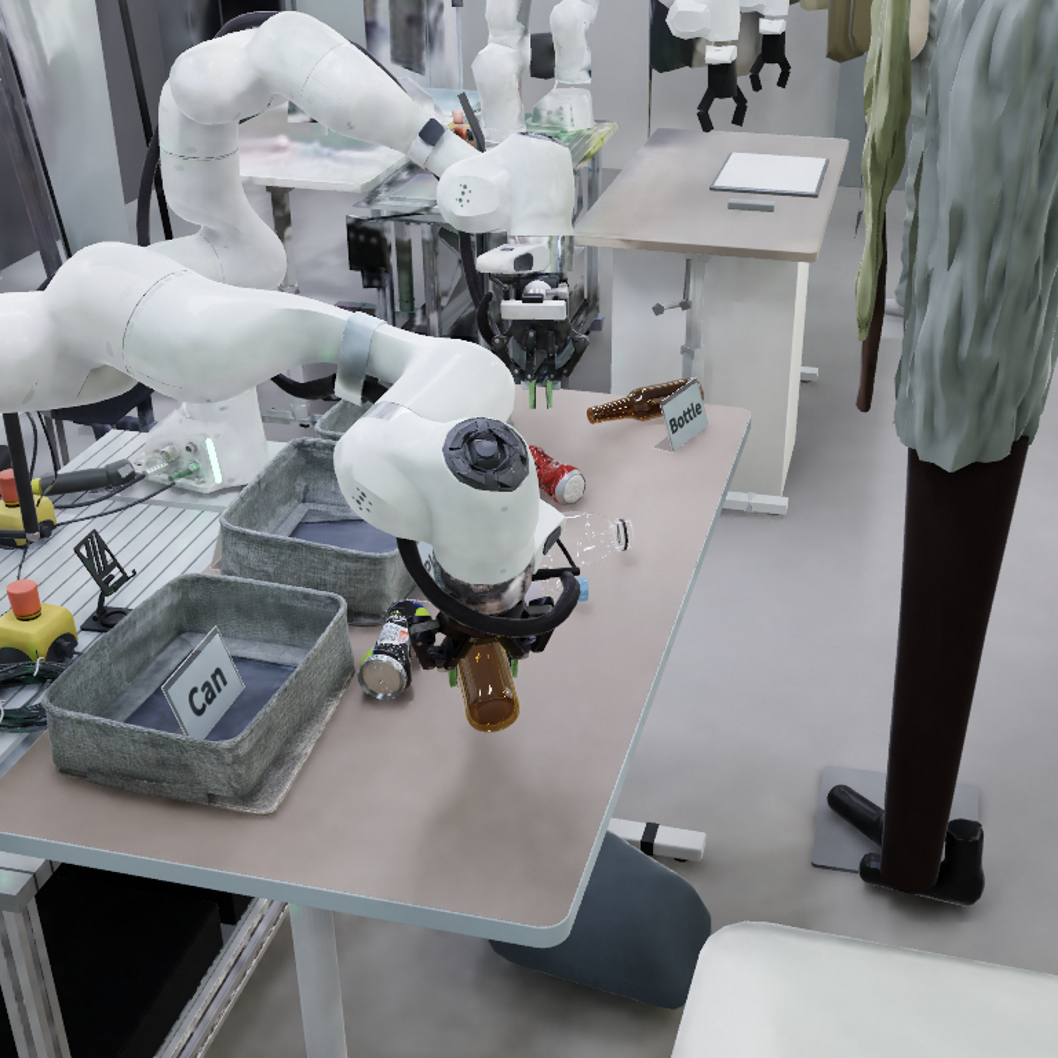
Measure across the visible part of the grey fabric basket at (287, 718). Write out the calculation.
Real size: about 27.0 cm
Edges: (71, 664), (334, 710)
Size in the image = sqrt((334 - 71)^2 + (710 - 664)^2) = 267 px
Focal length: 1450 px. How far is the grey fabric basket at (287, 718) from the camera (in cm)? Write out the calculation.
Depth = focal length * real size / size in the image = 1450 * 27.0 / 267 = 146.6 cm
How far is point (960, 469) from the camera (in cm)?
209.5
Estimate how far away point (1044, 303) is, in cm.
196.0
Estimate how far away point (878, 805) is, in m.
2.781
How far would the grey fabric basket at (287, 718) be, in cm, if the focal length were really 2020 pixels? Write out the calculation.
Depth = focal length * real size / size in the image = 2020 * 27.0 / 267 = 204.3 cm
